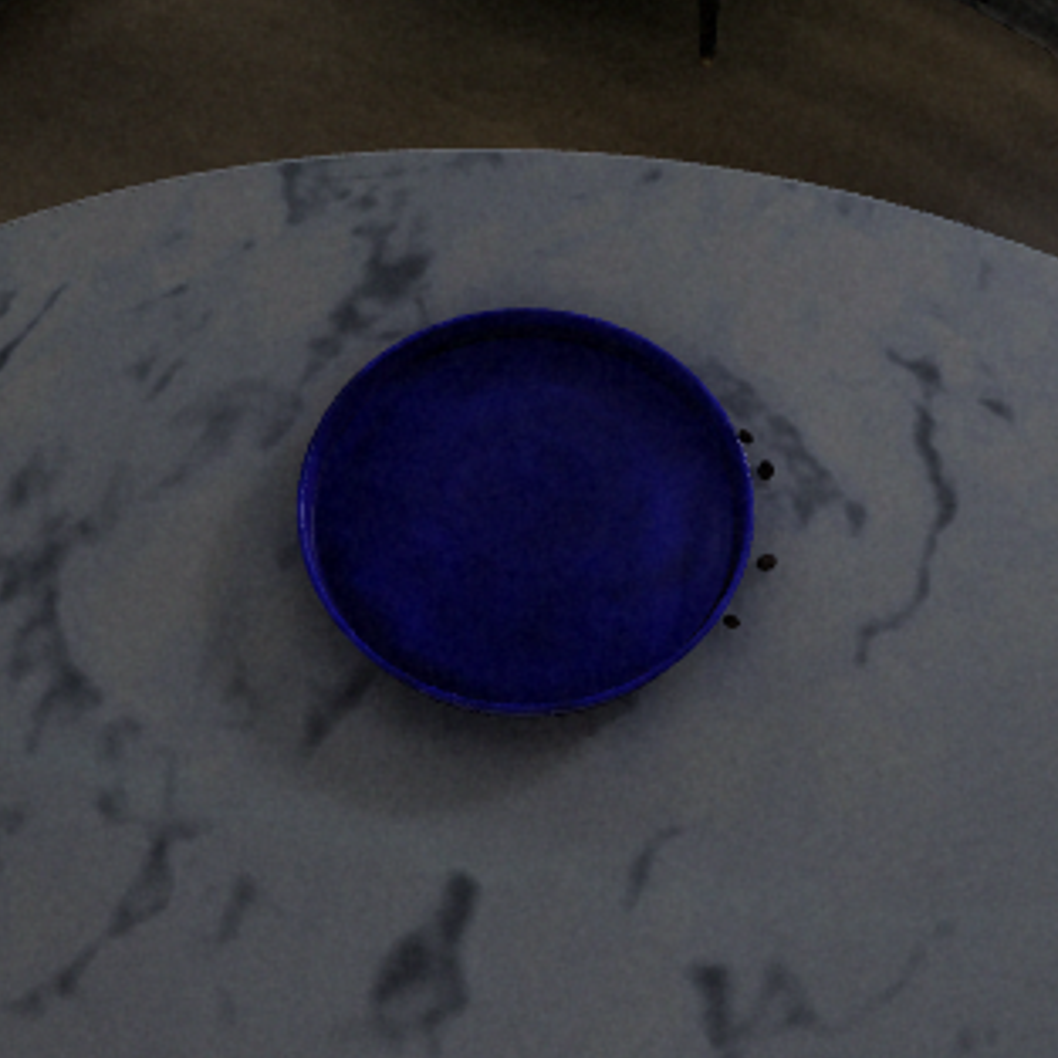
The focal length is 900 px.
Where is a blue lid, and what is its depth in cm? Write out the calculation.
Location: (488, 474)
Opposite edges: (297, 512), (753, 512)
Size in pixels = 753 − 297 = 456 px
Real size ≈ 8.9 cm
Depth = focal length × real size ÷ size in pixels = 900 × 8.9 ÷ 456 = 17.6 cm
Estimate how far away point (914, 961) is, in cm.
14.2
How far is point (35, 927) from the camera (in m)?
0.13
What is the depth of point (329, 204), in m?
0.21
